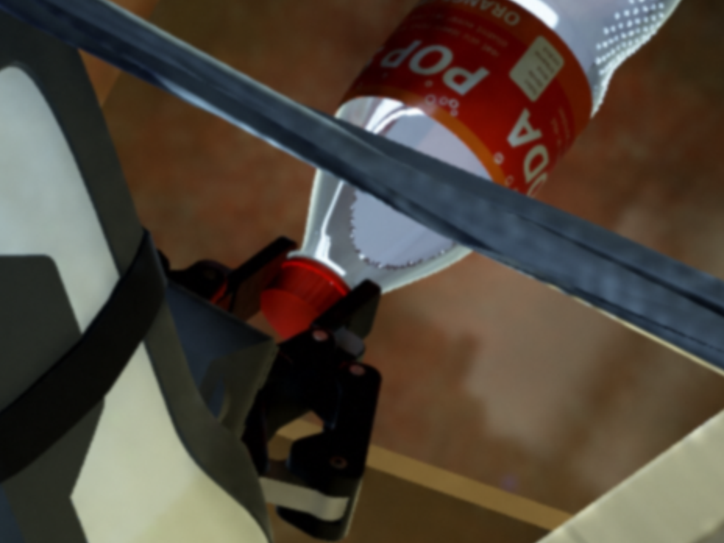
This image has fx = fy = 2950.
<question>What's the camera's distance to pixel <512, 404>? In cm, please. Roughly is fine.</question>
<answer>102 centimetres</answer>
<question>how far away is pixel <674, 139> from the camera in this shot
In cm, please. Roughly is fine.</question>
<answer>108 centimetres</answer>
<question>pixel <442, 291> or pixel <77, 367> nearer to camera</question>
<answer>pixel <77, 367></answer>
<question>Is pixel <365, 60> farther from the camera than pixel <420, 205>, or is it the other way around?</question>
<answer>pixel <365, 60></answer>
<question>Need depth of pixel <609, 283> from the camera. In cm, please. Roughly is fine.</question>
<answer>31 centimetres</answer>
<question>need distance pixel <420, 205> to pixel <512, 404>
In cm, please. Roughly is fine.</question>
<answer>69 centimetres</answer>
